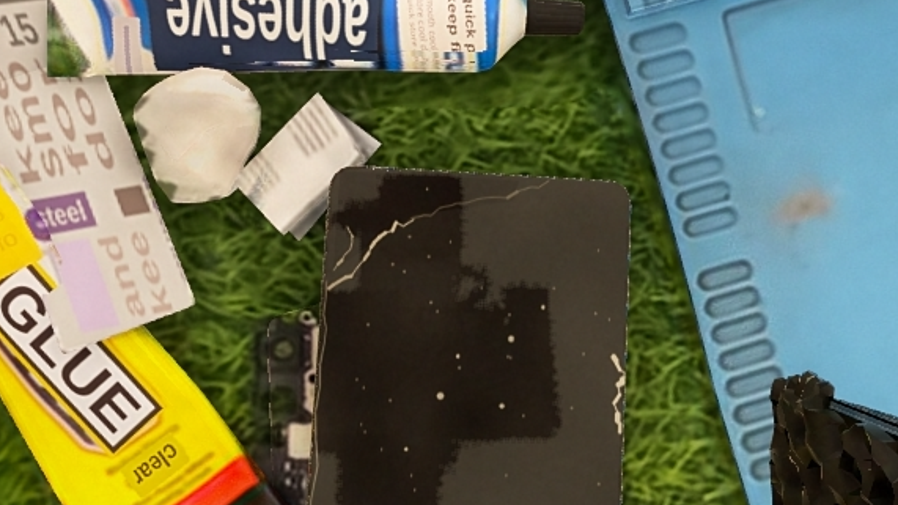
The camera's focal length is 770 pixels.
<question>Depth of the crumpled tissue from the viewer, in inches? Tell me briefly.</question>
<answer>Around 7.4 inches.</answer>
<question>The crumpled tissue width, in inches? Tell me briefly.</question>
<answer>The crumpled tissue: about 1.2 inches.</answer>
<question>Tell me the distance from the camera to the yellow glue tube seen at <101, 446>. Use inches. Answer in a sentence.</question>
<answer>Its depth is about 7.2 inches.</answer>
